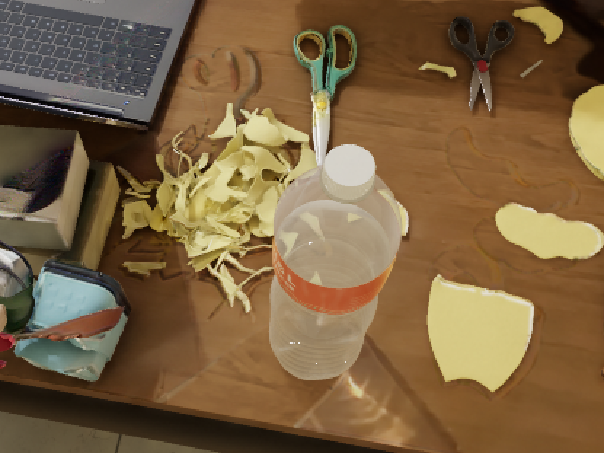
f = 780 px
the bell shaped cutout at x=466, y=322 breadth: 0.09 m
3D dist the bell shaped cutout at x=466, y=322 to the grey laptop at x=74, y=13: 0.57 m
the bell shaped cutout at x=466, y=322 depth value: 0.75 m
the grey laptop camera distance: 0.93 m
